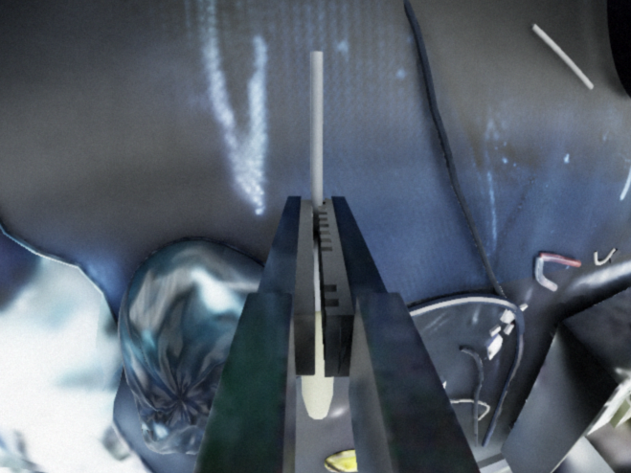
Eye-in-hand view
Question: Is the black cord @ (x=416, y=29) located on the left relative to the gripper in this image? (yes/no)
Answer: no

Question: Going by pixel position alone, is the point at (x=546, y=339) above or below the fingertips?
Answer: below

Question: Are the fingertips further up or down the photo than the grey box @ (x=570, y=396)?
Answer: up

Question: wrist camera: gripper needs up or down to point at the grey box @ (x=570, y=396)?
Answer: down

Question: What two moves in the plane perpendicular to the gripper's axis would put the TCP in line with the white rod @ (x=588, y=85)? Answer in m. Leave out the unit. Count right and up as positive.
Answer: (0.151, 0.057)

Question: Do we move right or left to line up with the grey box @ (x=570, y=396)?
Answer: right

